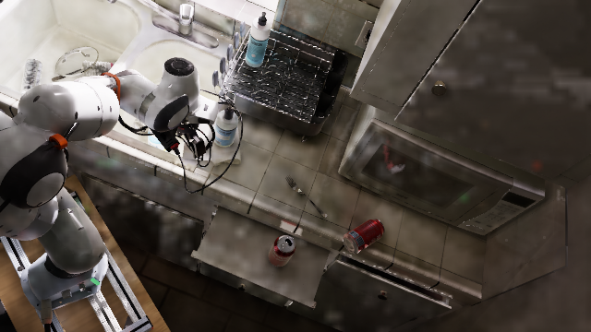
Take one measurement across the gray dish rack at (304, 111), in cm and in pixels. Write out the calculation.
True span ≈ 38.8 cm
Edge pixels: (227, 51), (334, 102)
Span in the image = √((334 - 227)² + (102 - 51)²) = 119 px
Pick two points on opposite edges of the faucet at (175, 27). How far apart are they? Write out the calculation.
True span ≈ 25.3 cm
Edge pixels: (152, 18), (218, 45)
Span in the image = √((218 - 152)² + (45 - 18)²) = 71 px
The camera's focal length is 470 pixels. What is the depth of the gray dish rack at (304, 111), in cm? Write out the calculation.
Depth = focal length × true span / span in the image = 470 × 38.8 / 119 = 153.2 cm
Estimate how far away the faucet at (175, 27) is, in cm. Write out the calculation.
Depth = focal length × true span / span in the image = 470 × 25.3 / 71 = 167.5 cm
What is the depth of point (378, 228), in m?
1.399
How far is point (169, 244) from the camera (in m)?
1.921
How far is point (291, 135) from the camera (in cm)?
157.1
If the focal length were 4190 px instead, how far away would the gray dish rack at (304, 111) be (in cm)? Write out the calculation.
Depth = focal length × true span / span in the image = 4190 × 38.8 / 119 = 1366.2 cm
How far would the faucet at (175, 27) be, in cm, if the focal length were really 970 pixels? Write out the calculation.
Depth = focal length × true span / span in the image = 970 × 25.3 / 71 = 345.6 cm
